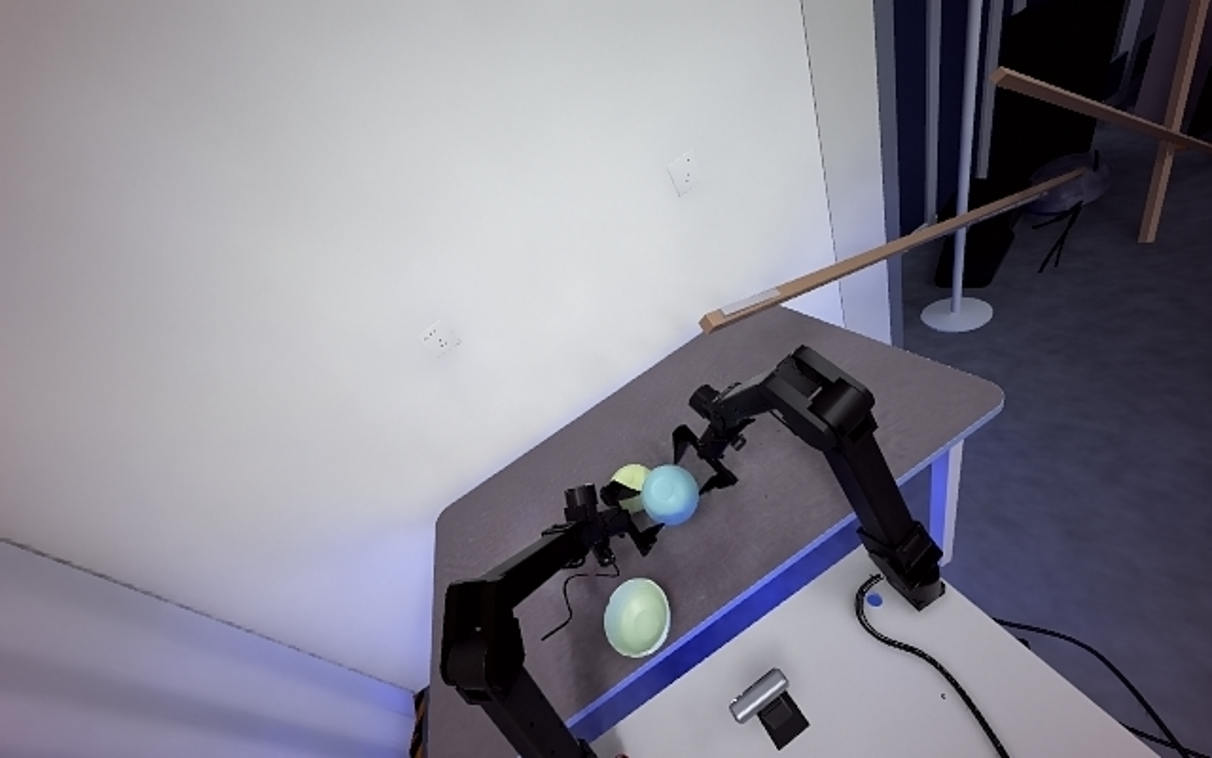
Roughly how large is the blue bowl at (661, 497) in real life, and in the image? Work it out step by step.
True size ≈ 12.5 cm
Edges: (670, 466), (670, 524)
Size in pixels = 524 − 466 = 58 px
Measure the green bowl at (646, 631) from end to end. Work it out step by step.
True size ≈ 12.9 cm
Edges: (604, 617), (669, 617)
Size in pixels = 669 − 604 = 65 px
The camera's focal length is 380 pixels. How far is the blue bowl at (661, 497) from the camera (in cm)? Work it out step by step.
Depth = focal length × true size / size in pixels = 380 × 12.5 / 58 = 81.9 cm
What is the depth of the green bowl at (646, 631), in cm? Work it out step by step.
Depth = focal length × true size / size in pixels = 380 × 12.9 / 65 = 75.4 cm
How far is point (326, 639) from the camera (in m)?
1.42
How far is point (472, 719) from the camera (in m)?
0.79
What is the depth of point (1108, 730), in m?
0.46
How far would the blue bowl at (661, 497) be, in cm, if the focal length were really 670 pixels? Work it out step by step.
Depth = focal length × true size / size in pixels = 670 × 12.5 / 58 = 144.4 cm
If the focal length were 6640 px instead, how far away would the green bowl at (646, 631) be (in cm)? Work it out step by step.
Depth = focal length × true size / size in pixels = 6640 × 12.9 / 65 = 1317.8 cm
